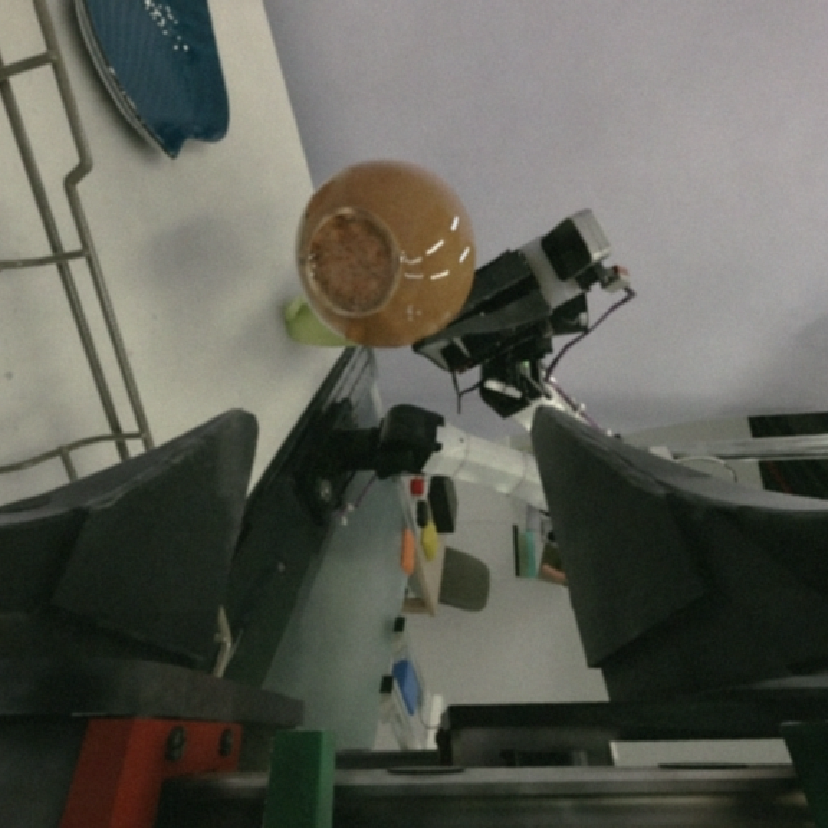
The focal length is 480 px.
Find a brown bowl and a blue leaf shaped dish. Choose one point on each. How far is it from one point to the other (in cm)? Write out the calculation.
Brown bowl: pixel (371, 217), depth ≈ 28.6 cm
Blue leaf shaped dish: pixel (171, 38), depth ≈ 44.2 cm
Gap in the image plane ≈ 29.9 cm
Depth gap = 44.2 - 28.6 = 15.6 cm
Distance = √(gap in the image plane² + depth gap²) = √(29.9² + 15.6²) = 33.7 cm
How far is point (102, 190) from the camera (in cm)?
36.4
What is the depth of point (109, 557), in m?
0.083
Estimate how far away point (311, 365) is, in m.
0.692
